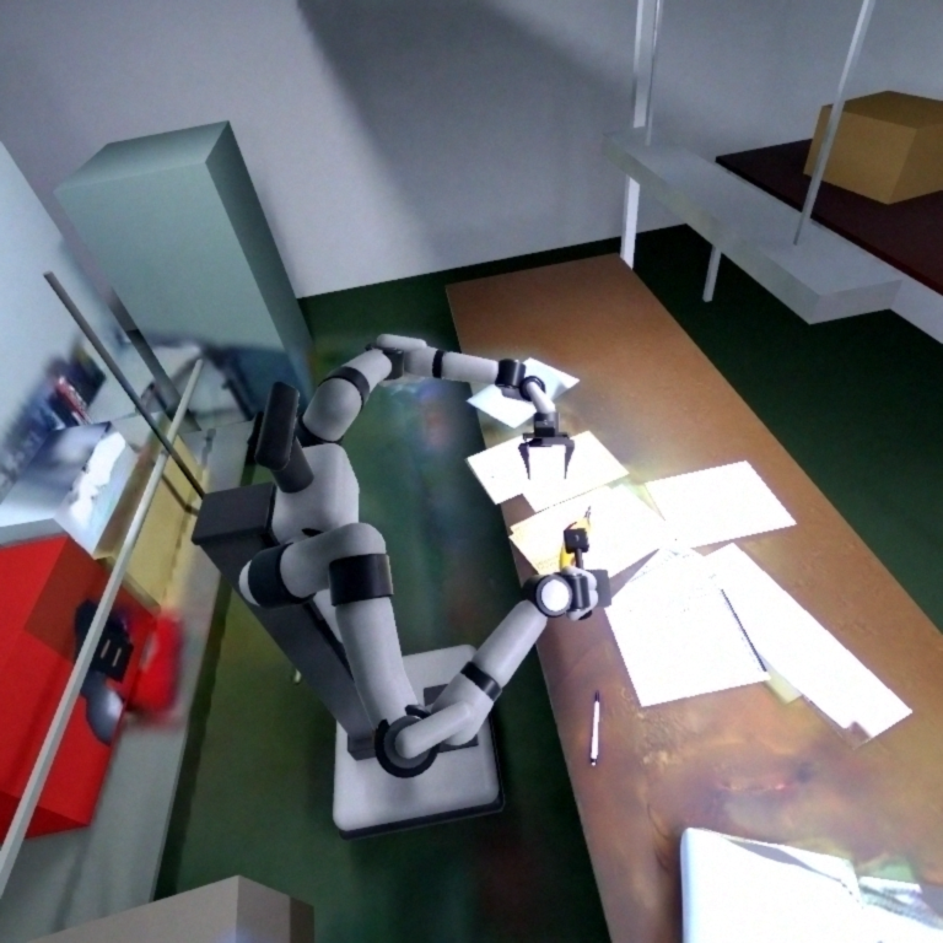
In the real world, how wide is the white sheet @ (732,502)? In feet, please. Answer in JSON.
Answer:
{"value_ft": 0.9}
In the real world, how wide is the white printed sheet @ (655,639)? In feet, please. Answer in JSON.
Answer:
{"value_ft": 0.8}
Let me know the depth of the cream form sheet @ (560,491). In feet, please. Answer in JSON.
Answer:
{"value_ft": 4.6}
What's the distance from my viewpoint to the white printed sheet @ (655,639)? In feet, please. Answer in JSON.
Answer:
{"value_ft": 3.6}
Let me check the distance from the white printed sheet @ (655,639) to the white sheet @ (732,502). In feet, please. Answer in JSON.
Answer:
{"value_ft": 1.4}
